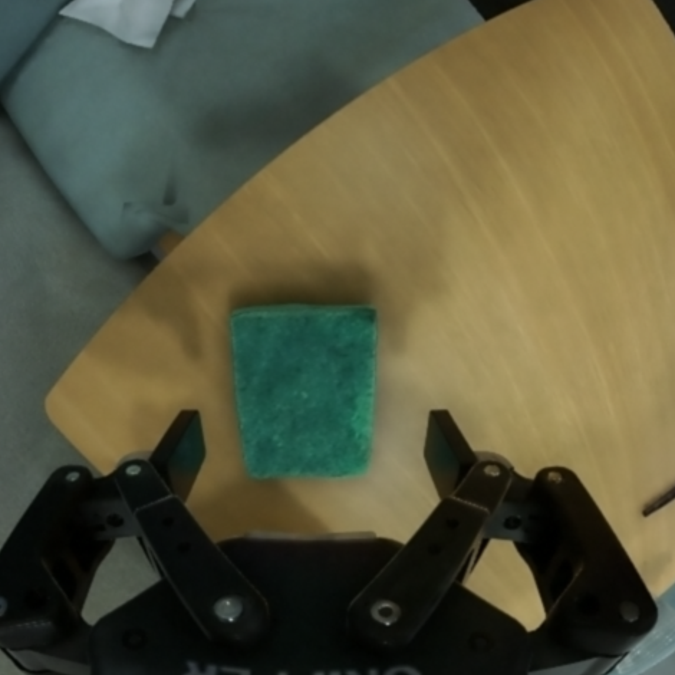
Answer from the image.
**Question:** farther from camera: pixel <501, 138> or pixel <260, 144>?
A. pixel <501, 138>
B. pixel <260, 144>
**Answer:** B

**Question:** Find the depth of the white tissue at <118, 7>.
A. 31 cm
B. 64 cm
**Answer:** A

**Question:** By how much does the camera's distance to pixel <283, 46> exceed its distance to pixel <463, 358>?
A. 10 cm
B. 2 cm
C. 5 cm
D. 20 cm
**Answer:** D

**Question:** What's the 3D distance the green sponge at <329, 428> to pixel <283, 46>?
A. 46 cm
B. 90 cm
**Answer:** A

